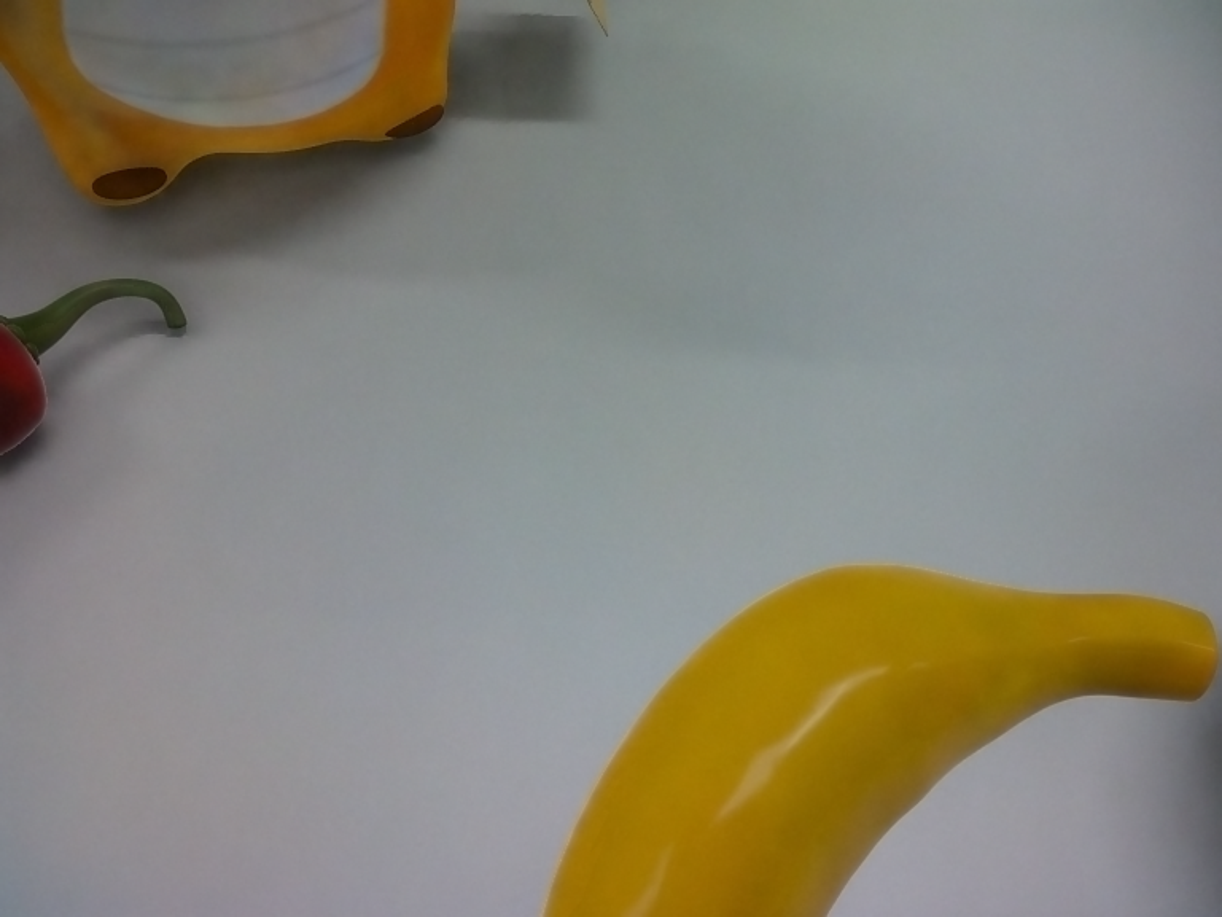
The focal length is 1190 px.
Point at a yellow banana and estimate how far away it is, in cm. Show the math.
Location: (810, 674)
Edges: (771, 591), (903, 816)
Size in pixels = √((903 − 771)² + (816 − 591)²) = 261 px
Real size ≈ 3.2 cm
Depth = focal length × real size / size in pixels = 1190 × 3.2 / 261 = 14.6 cm
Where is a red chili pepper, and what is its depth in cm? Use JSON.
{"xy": [32, 344], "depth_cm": 32.2}
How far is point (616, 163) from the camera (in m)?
0.407
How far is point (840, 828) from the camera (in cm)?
13.9
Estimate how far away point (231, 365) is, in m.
0.351
